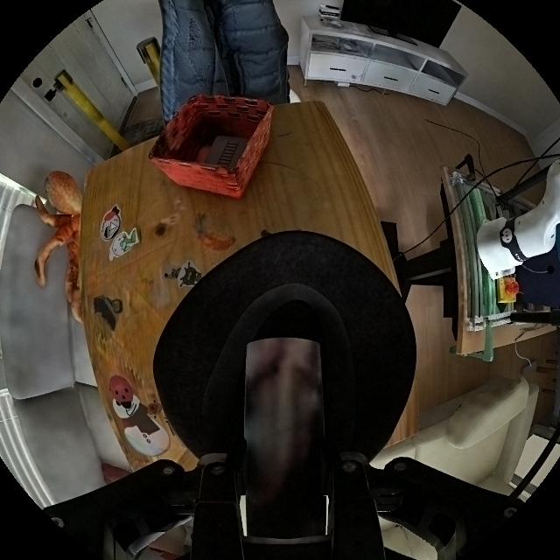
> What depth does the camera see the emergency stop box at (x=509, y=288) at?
Around 41.7 centimetres.
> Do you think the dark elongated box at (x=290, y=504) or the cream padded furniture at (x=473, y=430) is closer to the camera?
The dark elongated box.
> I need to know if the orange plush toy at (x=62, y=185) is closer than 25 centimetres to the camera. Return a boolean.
False
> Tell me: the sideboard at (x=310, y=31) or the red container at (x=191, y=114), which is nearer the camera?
The red container.
